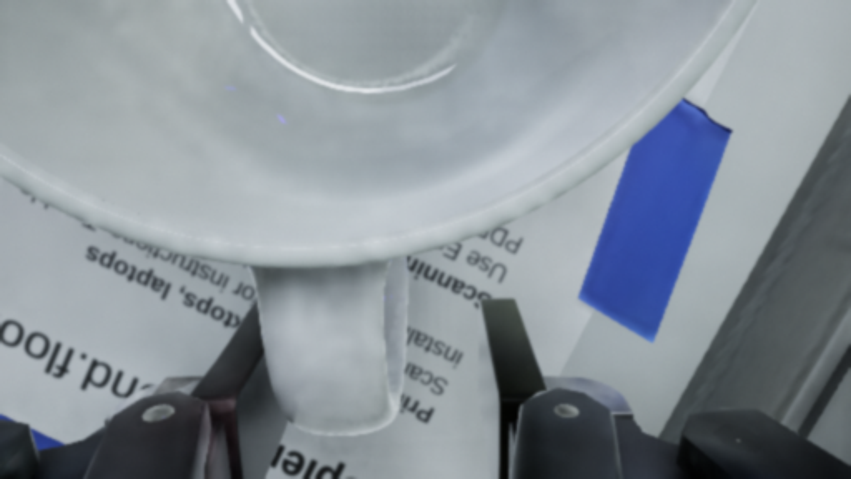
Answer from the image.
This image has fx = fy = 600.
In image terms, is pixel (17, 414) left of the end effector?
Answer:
yes
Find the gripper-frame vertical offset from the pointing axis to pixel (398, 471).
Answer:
down 5.5 centimeters
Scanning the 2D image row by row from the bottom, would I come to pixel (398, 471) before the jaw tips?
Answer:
yes
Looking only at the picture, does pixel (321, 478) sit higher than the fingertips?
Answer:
no
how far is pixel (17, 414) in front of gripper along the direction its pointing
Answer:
3.4 centimeters
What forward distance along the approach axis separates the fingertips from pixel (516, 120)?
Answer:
1.6 centimeters
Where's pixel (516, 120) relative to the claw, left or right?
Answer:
right
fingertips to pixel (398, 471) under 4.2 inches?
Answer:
yes
